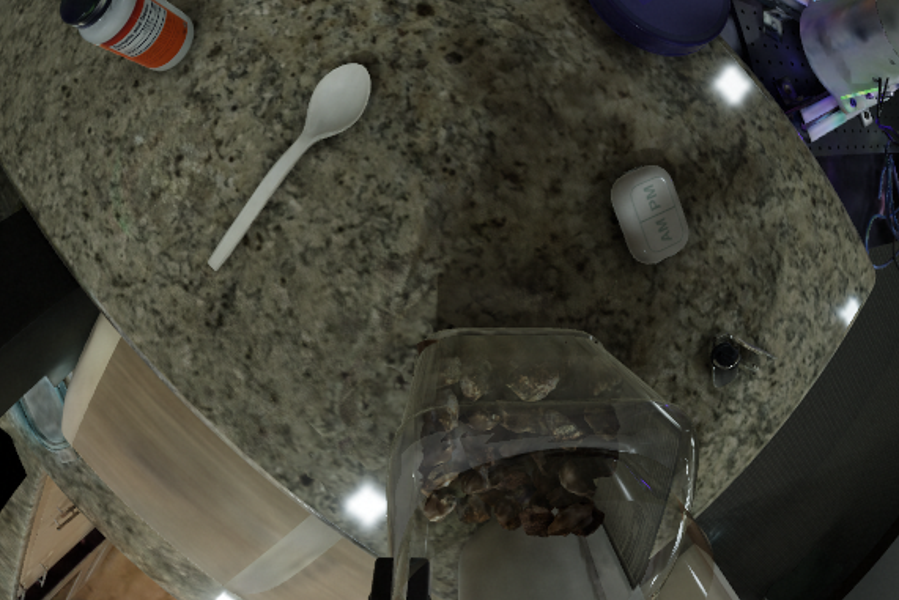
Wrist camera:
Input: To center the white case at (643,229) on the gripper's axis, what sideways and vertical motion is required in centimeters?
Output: 14.3 right / 14.0 up
